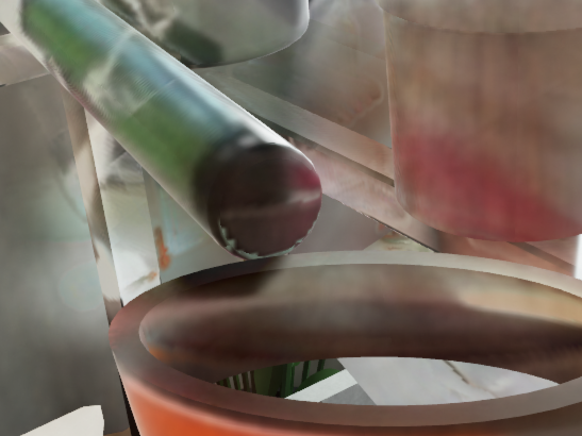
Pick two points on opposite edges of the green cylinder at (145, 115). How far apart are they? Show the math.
True span ≈ 2.0 cm
Edge pixels: (119, 142), (191, 70)
Span in the image = sqrt((191 - 119)^2 + (142 - 70)^2) = 102 px
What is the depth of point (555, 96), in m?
0.182
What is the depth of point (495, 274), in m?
0.155
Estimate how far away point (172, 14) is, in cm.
27.9
